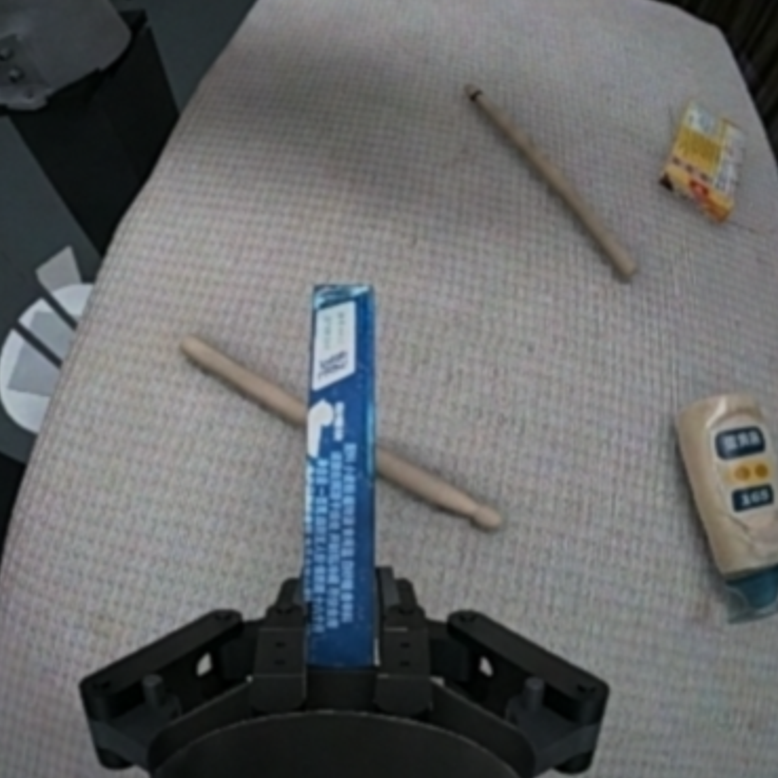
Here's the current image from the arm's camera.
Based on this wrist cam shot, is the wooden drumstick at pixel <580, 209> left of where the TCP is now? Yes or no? no
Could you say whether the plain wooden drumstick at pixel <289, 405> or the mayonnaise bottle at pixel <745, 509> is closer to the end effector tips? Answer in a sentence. If you compare the plain wooden drumstick at pixel <289, 405> and the mayonnaise bottle at pixel <745, 509>, the one nearest the gripper jaws is the plain wooden drumstick.
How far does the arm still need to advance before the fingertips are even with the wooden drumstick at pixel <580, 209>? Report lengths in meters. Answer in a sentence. In the pointing direction, the distance still to close between the jaws and the wooden drumstick at pixel <580, 209> is 0.216 m.
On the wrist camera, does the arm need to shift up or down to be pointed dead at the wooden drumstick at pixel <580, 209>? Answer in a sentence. To aim directly at the wooden drumstick at pixel <580, 209>, the end effector must shift, in its own camera frame, up.
